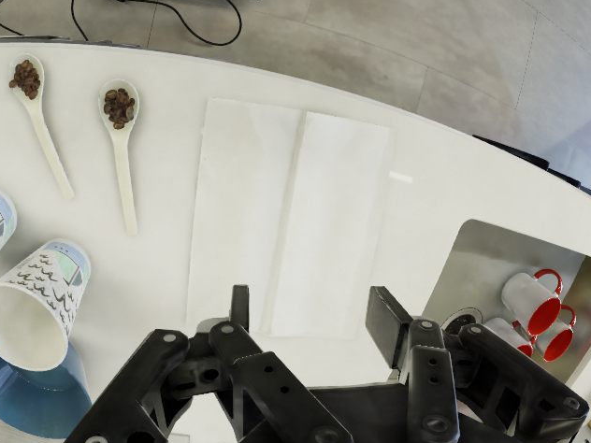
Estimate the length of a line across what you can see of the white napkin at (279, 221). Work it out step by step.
Actual size ≈ 18.5 cm
Edges: (194, 210), (377, 235)
Size in the image = sqrt((377 - 194)^2 + (235 - 210)^2) = 185 px
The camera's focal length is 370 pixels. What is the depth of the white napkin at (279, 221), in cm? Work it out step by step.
Depth = focal length * actual size / size in the image = 370 * 18.5 / 185 = 37.0 cm
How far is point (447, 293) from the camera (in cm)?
63.5
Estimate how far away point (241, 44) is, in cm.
100.7
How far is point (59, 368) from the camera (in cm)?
40.3
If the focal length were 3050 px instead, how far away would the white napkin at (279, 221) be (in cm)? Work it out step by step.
Depth = focal length * actual size / size in the image = 3050 * 18.5 / 185 = 305.0 cm
